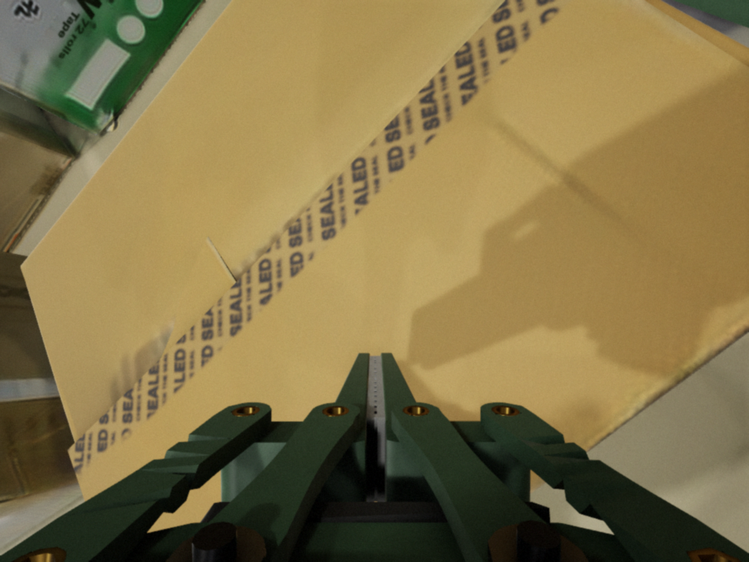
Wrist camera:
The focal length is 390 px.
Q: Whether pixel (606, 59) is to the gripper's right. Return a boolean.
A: true
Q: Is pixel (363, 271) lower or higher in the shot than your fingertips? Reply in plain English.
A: In the shot, pixel (363, 271) appears higher than the fingertips.
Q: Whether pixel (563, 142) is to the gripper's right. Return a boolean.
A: true
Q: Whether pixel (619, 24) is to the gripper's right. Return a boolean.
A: true
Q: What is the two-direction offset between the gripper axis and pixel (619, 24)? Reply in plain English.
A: Aligning the claw with pixel (619, 24) in the gripper frame takes 11.2 cm to the right and 15.8 cm up.
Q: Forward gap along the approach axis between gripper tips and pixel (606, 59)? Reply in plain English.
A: The along-axis distance from the fingertips to pixel (606, 59) works out to 2.3 cm.
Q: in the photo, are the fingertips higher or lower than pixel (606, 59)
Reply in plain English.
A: The fingertips are lower in the photo.
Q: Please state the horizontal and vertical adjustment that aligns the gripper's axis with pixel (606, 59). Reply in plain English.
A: To line the gripper up with pixel (606, 59) in its own frame, it should move 10.5 cm to the right and 14.2 cm up.
